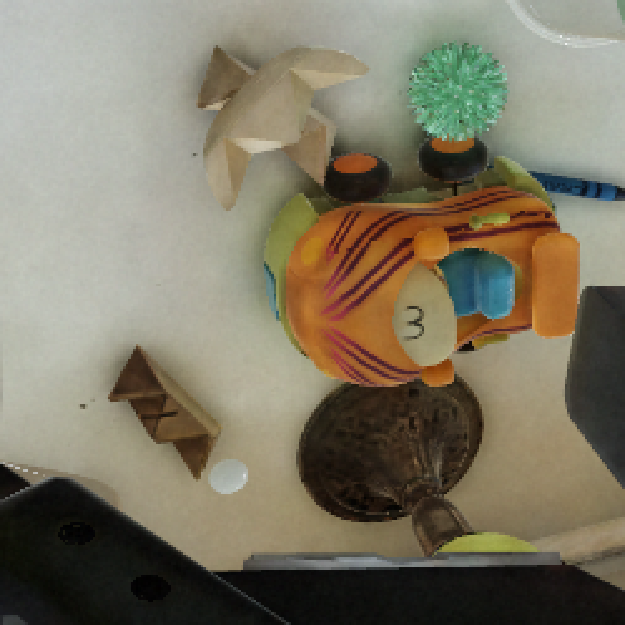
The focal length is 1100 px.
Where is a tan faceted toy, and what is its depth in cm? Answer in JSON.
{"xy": [292, 79], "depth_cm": 39.8}
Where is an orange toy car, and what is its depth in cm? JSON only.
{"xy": [483, 269], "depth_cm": 44.1}
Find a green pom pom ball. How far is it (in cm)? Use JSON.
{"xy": [465, 96], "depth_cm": 42.7}
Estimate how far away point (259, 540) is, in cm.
55.2
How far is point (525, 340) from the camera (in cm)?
52.9
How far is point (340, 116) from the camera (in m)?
0.457
